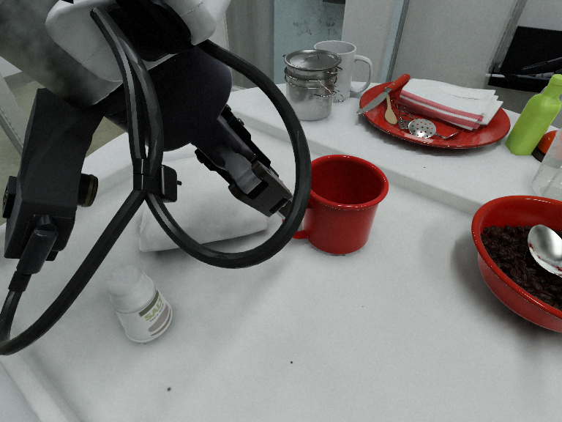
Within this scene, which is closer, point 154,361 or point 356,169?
point 154,361

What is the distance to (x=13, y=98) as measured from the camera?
3.465ft

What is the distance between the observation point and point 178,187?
419 millimetres

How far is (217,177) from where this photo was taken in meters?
0.43

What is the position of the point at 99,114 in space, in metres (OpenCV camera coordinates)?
(-0.096, -0.051, 0.173)

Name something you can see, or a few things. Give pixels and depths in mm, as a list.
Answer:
- green bottle [531,132]: 495 mm
- knife [392,87]: 644 mm
- folded napkin [421,96]: 597 mm
- red bowl [535,213]: 361 mm
- red cup [333,203]: 313 mm
- white seasoning bottle [140,300]: 268 mm

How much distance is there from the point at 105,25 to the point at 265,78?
0.06 metres

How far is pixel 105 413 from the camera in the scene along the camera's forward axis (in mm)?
258

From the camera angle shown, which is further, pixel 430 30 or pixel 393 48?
pixel 393 48

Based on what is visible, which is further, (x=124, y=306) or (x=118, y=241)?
(x=118, y=241)

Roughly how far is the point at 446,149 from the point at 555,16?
2.900ft

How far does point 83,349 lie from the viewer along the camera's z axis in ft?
0.97

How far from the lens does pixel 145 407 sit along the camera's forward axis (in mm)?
261

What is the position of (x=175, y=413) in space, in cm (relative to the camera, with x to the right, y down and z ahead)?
(-8.3, 16.0, 25.8)

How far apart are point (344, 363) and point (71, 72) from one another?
28.2cm

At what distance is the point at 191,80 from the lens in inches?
6.93

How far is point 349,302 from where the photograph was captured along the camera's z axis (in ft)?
1.08

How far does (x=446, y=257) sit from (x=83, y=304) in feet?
1.28
